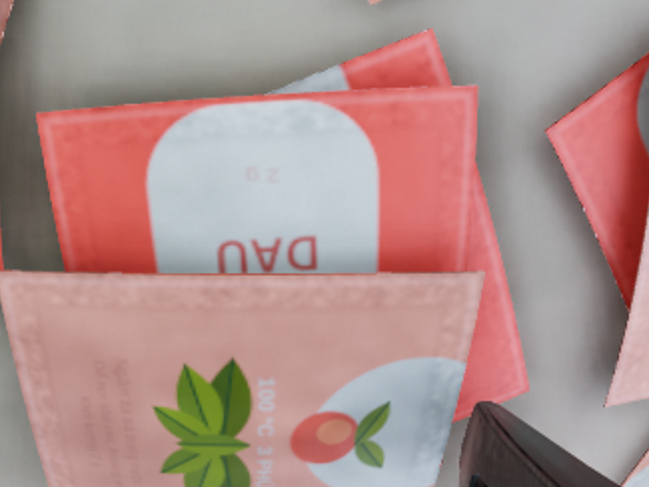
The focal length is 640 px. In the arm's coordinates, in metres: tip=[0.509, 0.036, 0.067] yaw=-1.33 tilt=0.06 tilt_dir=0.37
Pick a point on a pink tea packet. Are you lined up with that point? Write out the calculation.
Pink tea packet: pixel (322, 374)
Where the gripper would land: (208, 426)
Error right in the picture ≈ 0.018 m
Error up in the picture ≈ 0.010 m
Picture right, in the arm's axes = (cos(yaw), sin(yaw)) = (cos(-1.33), sin(-1.33)) = (0.238, -0.971)
Picture up, in the arm's axes = (-sin(yaw), cos(yaw)) = (0.971, 0.238)
Move = error right × picture right + error up × picture up = 0.018 × (0.238, -0.971) + 0.010 × (0.971, 0.238) = (0.014, -0.015) m
Target = tip + move = (0.509, 0.036) + (0.014, -0.015) = (0.523, 0.021) m
Length of the move = √(0.014² + (-0.015)²) = 0.021 m
Lined up (within 0.02 m)? 0.021 ≥ 0.02, so no
